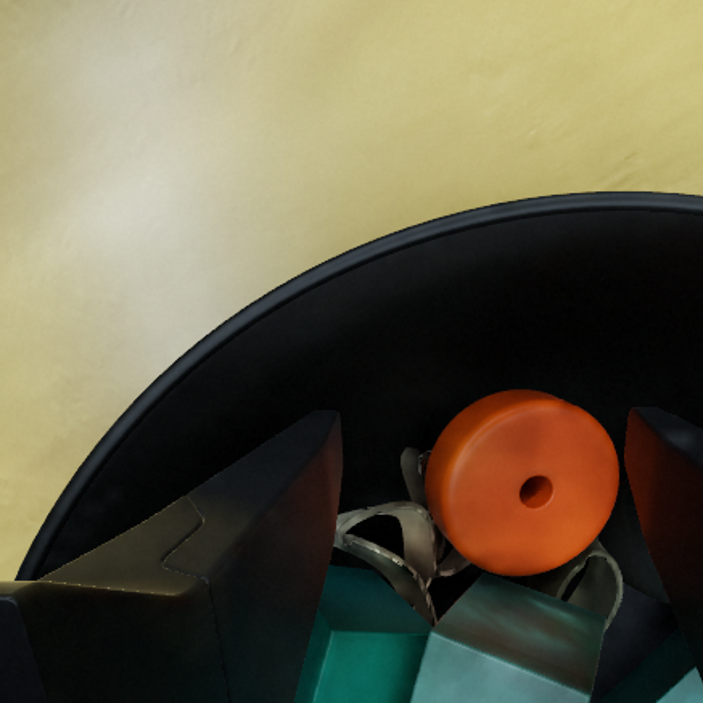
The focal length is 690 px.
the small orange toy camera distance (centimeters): 13.2
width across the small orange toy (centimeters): 3.6
